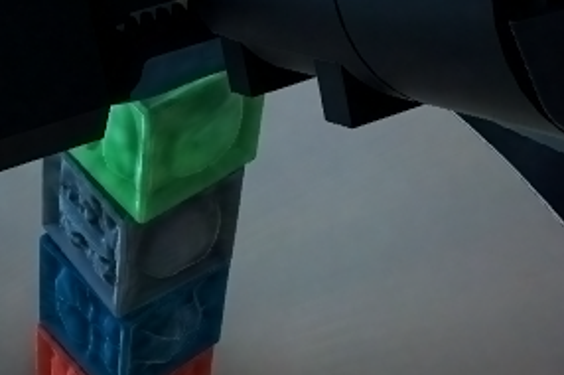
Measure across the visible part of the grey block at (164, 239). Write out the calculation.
Physical size: about 7.4 cm
Opposite edges: (45, 229), (234, 246)
Size in pixels = sqrt((234 - 45)^2 + (246 - 229)^2) = 190 px
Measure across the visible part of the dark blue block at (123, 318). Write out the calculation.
Physical size: about 7.5 cm
Opposite edges: (39, 306), (220, 333)
Size in pixels = sqrt((220 - 39)^2 + (333 - 306)^2) = 183 px
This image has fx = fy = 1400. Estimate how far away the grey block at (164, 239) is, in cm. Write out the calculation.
Depth = focal length * physical size / size in pixels = 1400 * 7.4 / 190 = 54.5 cm
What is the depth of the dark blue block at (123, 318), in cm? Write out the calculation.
Depth = focal length * physical size / size in pixels = 1400 * 7.5 / 183 = 57.4 cm
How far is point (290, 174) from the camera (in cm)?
72.8
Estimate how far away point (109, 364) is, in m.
0.547
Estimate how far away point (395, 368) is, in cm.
63.9
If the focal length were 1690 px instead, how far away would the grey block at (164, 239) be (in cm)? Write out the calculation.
Depth = focal length * physical size / size in pixels = 1690 * 7.4 / 190 = 65.8 cm
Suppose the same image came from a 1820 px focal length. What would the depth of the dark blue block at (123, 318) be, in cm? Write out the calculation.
Depth = focal length * physical size / size in pixels = 1820 * 7.5 / 183 = 74.6 cm
